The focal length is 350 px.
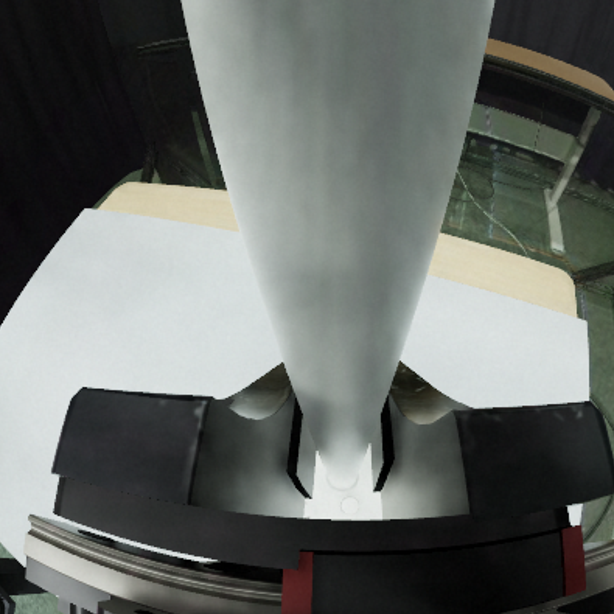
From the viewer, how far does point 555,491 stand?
26mm

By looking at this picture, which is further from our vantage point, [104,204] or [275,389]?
[104,204]

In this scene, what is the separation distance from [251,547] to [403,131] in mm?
35

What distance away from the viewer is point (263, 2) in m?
0.012

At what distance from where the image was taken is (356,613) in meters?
0.023

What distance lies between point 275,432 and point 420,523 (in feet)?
0.149

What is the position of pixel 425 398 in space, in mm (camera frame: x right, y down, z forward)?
(27, 21, 77)

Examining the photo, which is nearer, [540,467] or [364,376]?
[540,467]

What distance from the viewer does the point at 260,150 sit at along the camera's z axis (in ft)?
0.067

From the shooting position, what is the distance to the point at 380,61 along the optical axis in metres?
0.014

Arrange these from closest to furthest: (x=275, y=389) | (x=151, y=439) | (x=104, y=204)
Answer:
(x=151, y=439)
(x=275, y=389)
(x=104, y=204)

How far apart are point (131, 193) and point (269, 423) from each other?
2.118 ft

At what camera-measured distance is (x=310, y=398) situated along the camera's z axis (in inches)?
2.37

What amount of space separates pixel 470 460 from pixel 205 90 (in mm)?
38

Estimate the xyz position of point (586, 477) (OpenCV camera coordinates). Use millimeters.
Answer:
(29, 18, 26)

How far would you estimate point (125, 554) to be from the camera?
3.1 cm

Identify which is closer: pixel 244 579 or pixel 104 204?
pixel 244 579

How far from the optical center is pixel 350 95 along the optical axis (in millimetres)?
16

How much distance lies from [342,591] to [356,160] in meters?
0.035

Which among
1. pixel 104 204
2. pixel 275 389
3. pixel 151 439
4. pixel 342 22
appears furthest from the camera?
pixel 104 204

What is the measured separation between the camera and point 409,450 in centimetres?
5.9

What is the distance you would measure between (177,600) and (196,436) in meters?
0.020

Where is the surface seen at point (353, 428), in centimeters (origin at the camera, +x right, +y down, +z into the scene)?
(1.0, 2.6, 7.3)
